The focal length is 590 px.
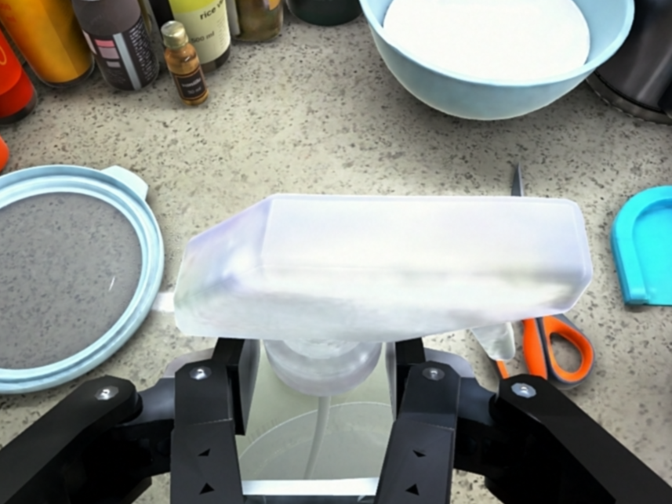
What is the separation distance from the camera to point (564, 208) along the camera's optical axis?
122mm

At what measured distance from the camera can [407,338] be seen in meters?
0.137

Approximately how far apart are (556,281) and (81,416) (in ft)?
0.323

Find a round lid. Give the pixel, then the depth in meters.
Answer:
(74, 240), 0.466 meters

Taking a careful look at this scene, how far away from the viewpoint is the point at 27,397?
0.408 metres

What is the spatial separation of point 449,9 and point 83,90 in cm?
35.1

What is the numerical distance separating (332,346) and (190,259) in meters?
0.039

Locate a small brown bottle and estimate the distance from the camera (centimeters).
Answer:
(196,92), 52.6 centimeters

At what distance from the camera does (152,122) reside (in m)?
0.531

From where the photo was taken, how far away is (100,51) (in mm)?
507

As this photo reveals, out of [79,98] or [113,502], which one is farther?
[79,98]

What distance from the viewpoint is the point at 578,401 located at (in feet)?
1.334

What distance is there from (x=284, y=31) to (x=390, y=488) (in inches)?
22.05

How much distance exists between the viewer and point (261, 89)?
1.808ft

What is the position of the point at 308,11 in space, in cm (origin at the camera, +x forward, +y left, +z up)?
(57.9, 2.7, 23.5)

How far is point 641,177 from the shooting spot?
502mm

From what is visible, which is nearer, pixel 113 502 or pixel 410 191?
pixel 113 502

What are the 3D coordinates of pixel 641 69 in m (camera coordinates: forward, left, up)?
(0.499, -0.258, 0.154)

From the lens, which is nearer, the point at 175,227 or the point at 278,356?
the point at 278,356
